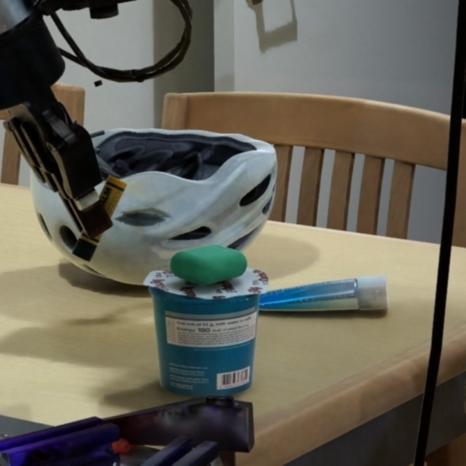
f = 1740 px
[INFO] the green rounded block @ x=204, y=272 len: 0.06 m.
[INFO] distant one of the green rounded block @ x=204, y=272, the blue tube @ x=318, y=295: The blue tube.
